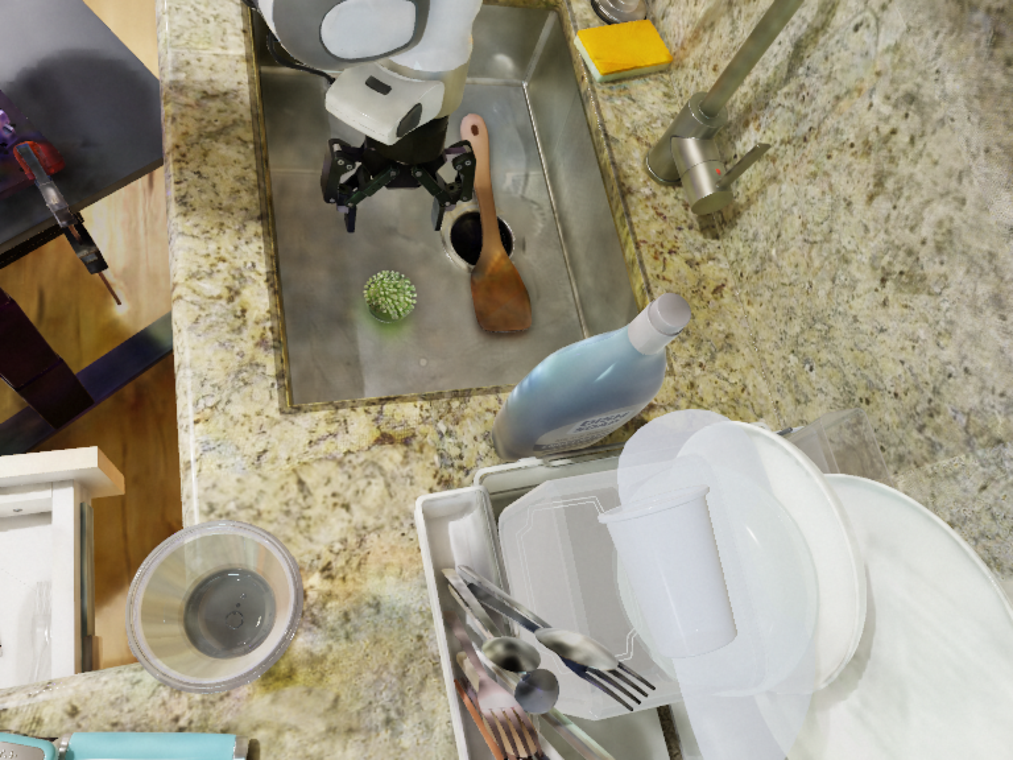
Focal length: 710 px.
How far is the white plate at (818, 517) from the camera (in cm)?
47.0
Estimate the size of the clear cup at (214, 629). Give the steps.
Real size ≈ 10.3 cm
Opposite edges: (214, 521), (214, 692)
Size in the image = 692 - 521 = 171 px
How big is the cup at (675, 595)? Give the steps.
Real size ≈ 11.3 cm
Opposite edges: (651, 496), (691, 656)
Size in the image = √((691 - 651)² + (656 - 496)²) = 165 px
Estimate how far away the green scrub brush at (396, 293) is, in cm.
84.9
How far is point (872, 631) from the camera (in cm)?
52.1
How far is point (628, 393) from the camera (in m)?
0.53
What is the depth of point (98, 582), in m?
1.30
